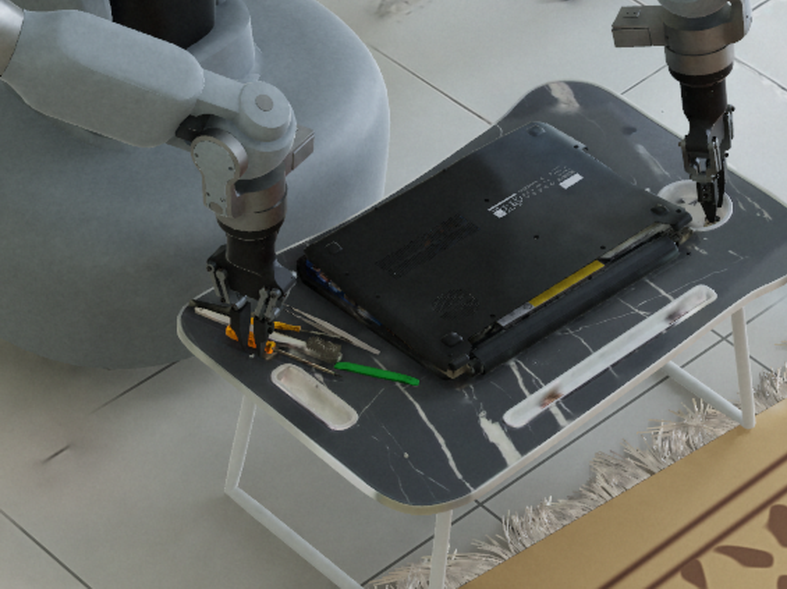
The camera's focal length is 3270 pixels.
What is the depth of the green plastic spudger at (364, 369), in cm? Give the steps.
Real size ≈ 9.0 cm
Endpoints: (335, 363), (418, 382)
Size in pixels = √((418 − 335)² + (382 − 363)²) = 85 px
Distance from the camera = focal length × real size / size in pixels = 3270 × 9.0 / 85 = 346.2 cm
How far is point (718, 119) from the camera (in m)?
3.509
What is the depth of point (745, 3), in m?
3.423
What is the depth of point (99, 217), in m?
3.595
